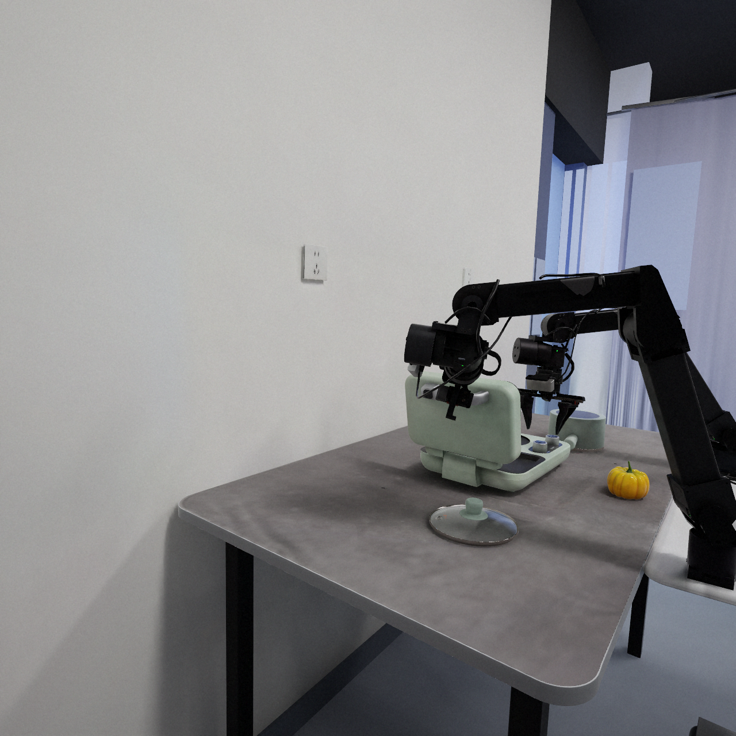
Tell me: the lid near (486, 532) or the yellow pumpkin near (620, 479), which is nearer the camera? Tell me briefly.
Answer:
That would be the lid.
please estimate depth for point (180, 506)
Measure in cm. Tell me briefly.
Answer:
It's 93.4 centimetres away.
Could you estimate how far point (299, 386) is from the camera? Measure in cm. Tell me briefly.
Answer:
It's about 121.7 centimetres away.
